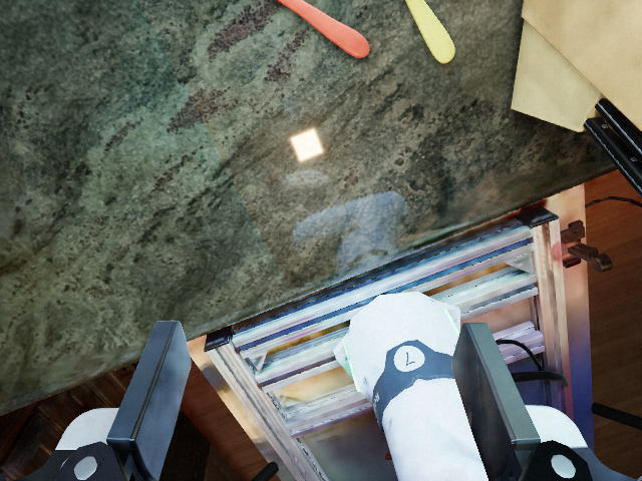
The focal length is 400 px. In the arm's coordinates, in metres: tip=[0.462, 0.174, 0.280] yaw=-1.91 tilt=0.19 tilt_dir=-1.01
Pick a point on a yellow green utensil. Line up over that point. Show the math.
Yellow green utensil: at (442, 54)
Going straight down, the gripper lands at: (285, 120)
Error right in the picture ≈ 0.159 m
Error up in the picture ≈ 0.060 m
Picture right, in the arm's axes = (cos(yaw), sin(yaw)) = (cos(-1.91), sin(-1.91)) = (-0.333, -0.943)
Picture up, in the arm's axes = (-sin(yaw), cos(yaw)) = (0.943, -0.333)
Move = error right × picture right + error up × picture up = 0.159 × (-0.333, -0.943) + 0.060 × (0.943, -0.333) = (0.004, -0.170) m
New position = tip + move = (0.462, 0.174) + (0.004, -0.170) = (0.466, 0.004) m
Distance to move = √(0.004² + (-0.170)²) = 0.170 m
Already lined up (within 0.02 m)? 0.170 ≥ 0.02, so no
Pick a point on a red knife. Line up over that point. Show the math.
Red knife: at (343, 38)
Going straight down, the gripper lands at: (285, 120)
Error right in the picture ≈ 0.058 m
Error up in the picture ≈ 0.075 m
Picture right, in the arm's axes = (cos(yaw), sin(yaw)) = (cos(-1.91), sin(-1.91)) = (-0.333, -0.943)
Picture up, in the arm's axes = (-sin(yaw), cos(yaw)) = (0.943, -0.333)
Move = error right × picture right + error up × picture up = 0.058 × (-0.333, -0.943) + 0.075 × (0.943, -0.333) = (0.051, -0.080) m
New position = tip + move = (0.462, 0.174) + (0.051, -0.080) = (0.513, 0.094) m
Distance to move = √(0.051² + (-0.080)²) = 0.095 m
Already lined up (within 0.02 m)? 0.095 ≥ 0.02, so no
